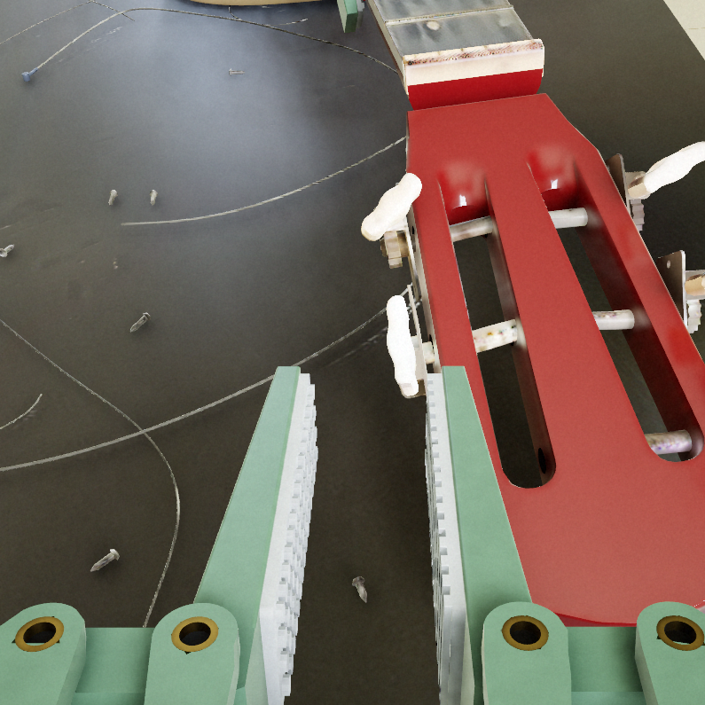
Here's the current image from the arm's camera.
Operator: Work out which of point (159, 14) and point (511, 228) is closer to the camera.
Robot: Point (511, 228)
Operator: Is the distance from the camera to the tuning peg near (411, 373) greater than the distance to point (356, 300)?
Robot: No
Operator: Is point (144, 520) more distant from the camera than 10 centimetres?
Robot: Yes
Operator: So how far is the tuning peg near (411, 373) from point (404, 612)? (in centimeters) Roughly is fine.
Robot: 8 centimetres
